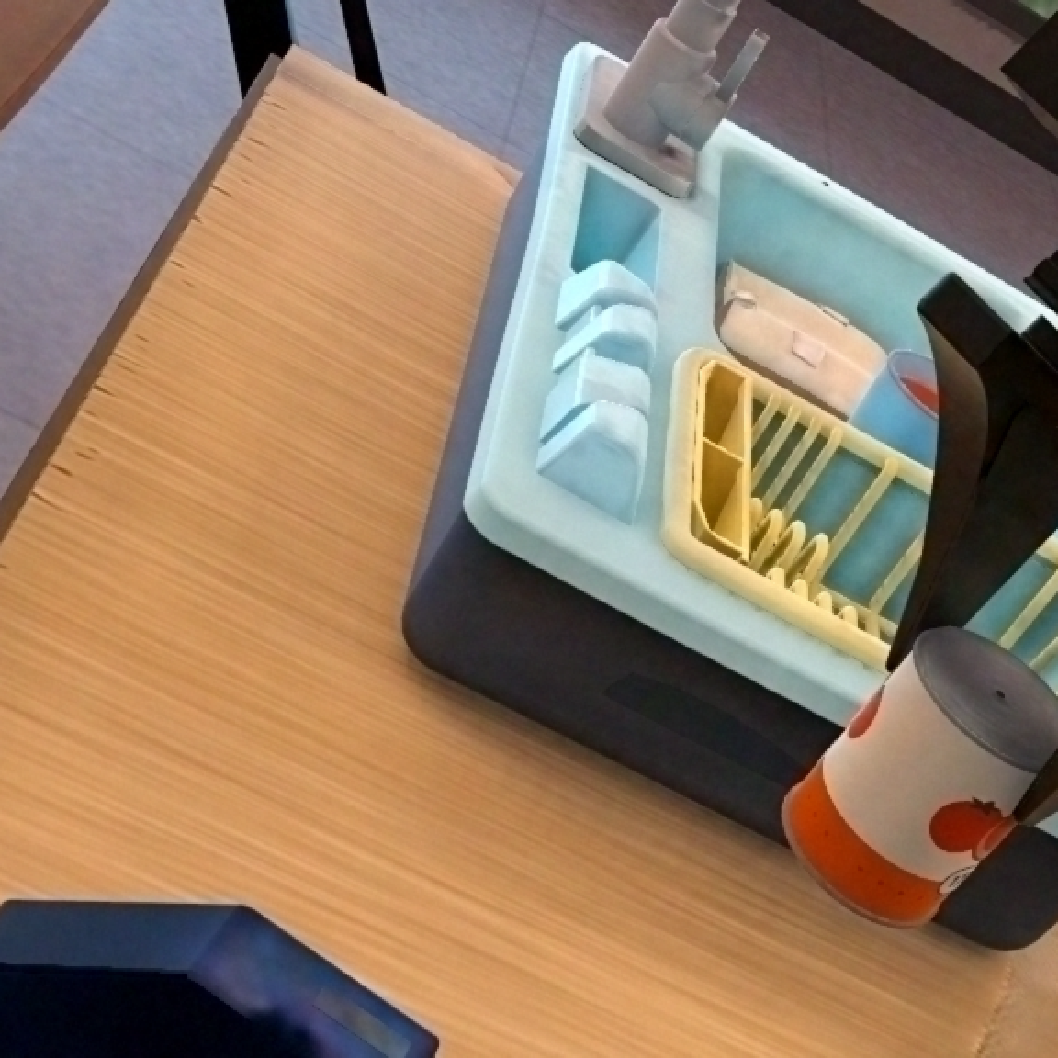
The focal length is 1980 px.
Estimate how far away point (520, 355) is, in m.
0.611
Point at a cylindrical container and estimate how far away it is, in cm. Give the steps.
Location: (899, 783)
Opposite edges: (835, 741), (975, 867)
Size in the image = √((975 - 835)² + (867 - 741)²) = 188 px
True size ≈ 4.4 cm
Depth = focal length · true size / size in the image = 1980 · 4.4 / 188 = 46.3 cm
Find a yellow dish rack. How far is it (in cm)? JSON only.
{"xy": [704, 392], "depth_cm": 64.5}
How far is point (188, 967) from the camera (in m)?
0.390
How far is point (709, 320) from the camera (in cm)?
70.4
